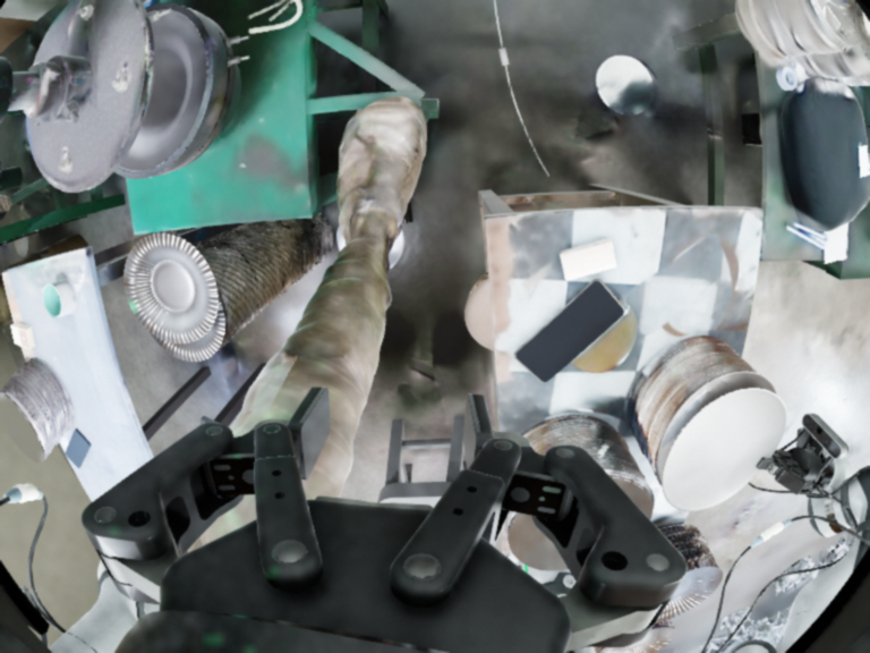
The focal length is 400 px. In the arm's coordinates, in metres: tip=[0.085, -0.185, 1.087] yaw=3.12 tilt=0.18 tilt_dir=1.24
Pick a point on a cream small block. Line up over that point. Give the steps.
Cream small block: pixel (593, 262)
Going straight down, the gripper lands at: (452, 191)
Gap right in the image ≈ 0.208 m
Gap up in the image ≈ -0.015 m
Image right, in the arm's axes = (cos(yaw), sin(yaw)) = (cos(3.12), sin(3.12)) = (-1.000, 0.022)
Image up, in the arm's axes = (-sin(yaw), cos(yaw)) = (-0.022, -1.000)
Move = gap right × image right + gap up × image up = 0.208 × (-1.000, 0.022) + (-0.015) × (-0.022, -1.000) = (-0.208, 0.020) m
New position = tip + move = (0.085, -0.185) + (-0.208, 0.020) = (-0.123, -0.165) m
Length of the move = √((-0.208)² + 0.020²) = 0.209 m
Lined up before the move (within 0.02 m)? 0.209 ≥ 0.02, so no
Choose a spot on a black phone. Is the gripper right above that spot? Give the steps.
Black phone: pixel (570, 322)
Going straight down, the gripper lands at: (452, 191)
Gap right in the image ≈ 0.191 m
Gap up in the image ≈ -0.106 m
Image right, in the arm's axes = (cos(yaw), sin(yaw)) = (cos(3.12), sin(3.12)) = (-1.000, 0.022)
Image up, in the arm's axes = (-sin(yaw), cos(yaw)) = (-0.022, -1.000)
Move = gap right × image right + gap up × image up = 0.191 × (-1.000, 0.022) + (-0.106) × (-0.022, -1.000) = (-0.189, 0.110) m
New position = tip + move = (0.085, -0.185) + (-0.189, 0.110) = (-0.104, -0.075) m
Length of the move = √((-0.189)² + 0.110²) = 0.219 m
Lined up (within 0.02 m)? 0.219 ≥ 0.02, so no
